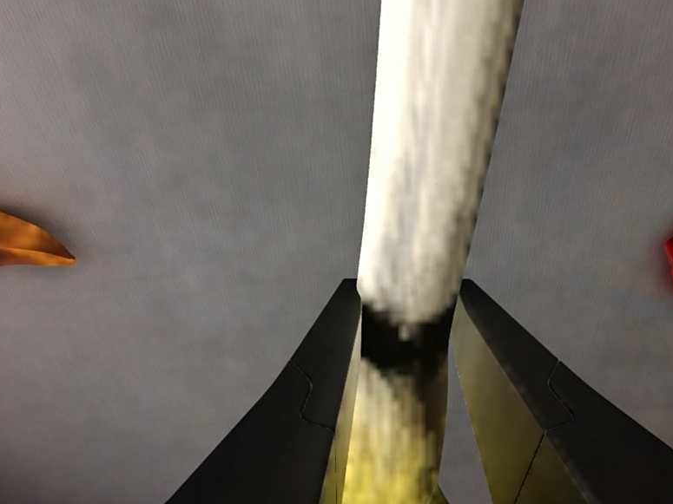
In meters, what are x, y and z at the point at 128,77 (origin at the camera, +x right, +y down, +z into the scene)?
(-0.067, -0.056, 0.193)

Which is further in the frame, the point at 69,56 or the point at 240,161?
the point at 240,161

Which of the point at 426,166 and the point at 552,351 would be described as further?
the point at 552,351

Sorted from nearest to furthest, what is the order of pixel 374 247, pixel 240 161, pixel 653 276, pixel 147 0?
pixel 374 247 → pixel 147 0 → pixel 240 161 → pixel 653 276

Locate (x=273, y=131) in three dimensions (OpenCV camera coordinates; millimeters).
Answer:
(-22, -41, 206)

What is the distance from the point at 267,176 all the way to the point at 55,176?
0.077 metres

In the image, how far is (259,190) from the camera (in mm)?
222

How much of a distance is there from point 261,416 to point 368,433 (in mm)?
66

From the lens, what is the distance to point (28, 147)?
0.211m

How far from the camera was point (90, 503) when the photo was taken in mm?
393

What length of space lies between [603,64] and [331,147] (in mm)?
92

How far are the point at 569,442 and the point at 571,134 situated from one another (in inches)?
5.74

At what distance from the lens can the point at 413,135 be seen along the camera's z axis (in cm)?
9.6

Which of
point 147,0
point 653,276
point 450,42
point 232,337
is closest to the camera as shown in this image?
point 450,42

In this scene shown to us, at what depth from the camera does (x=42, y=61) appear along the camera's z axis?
18.9 cm

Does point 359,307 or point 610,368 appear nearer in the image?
point 359,307

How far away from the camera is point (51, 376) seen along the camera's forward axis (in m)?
0.301

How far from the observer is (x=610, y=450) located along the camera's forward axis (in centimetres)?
8.4

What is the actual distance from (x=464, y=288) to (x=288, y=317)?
149mm

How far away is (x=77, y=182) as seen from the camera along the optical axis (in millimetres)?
221

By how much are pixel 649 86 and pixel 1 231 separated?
0.758 feet

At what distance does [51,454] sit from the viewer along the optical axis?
0.351m

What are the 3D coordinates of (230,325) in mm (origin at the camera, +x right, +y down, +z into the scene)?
(-48, 34, 274)
